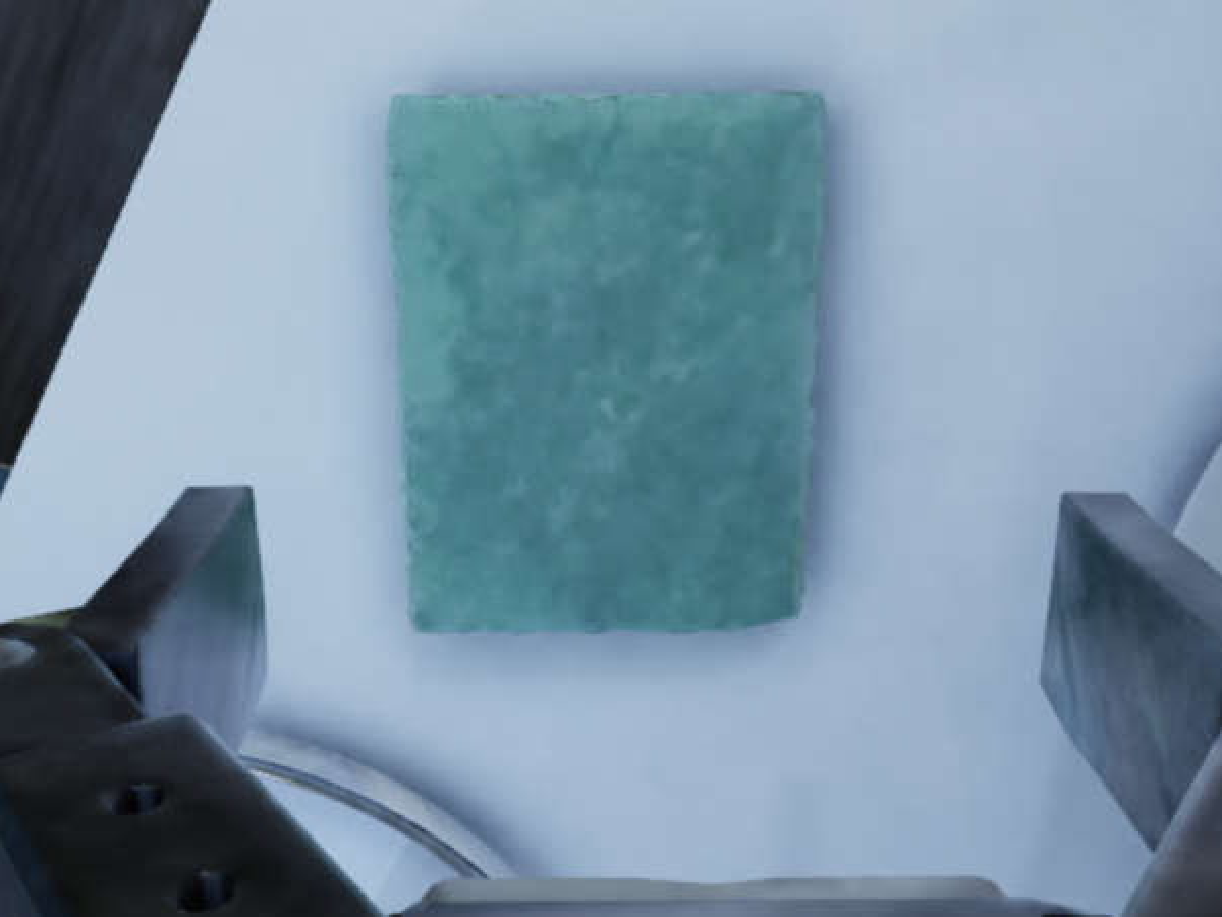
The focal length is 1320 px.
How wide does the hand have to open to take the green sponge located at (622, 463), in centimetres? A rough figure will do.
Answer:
6 cm
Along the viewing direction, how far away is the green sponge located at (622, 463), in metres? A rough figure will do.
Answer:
0.20 m
